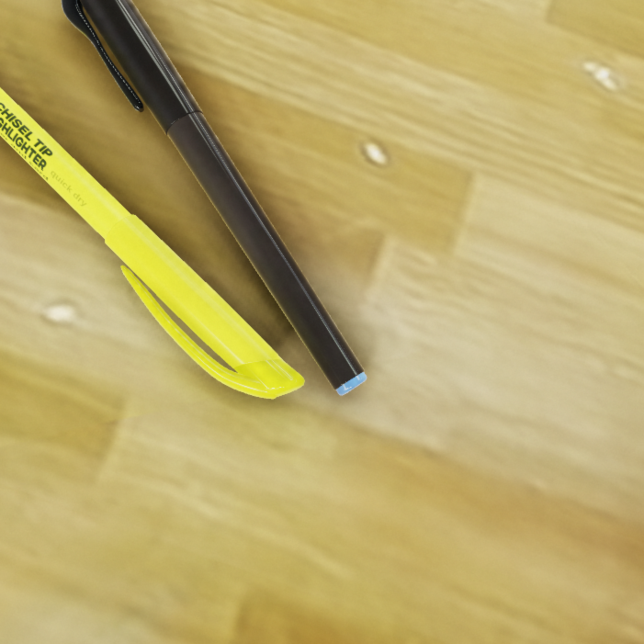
the black pen at (x=263, y=258) z-depth (mm) = 223
the black pen at (x=263, y=258) grasp width (mm) = 10
the black pen at (x=263, y=258) longest visible dimension (mm) = 86
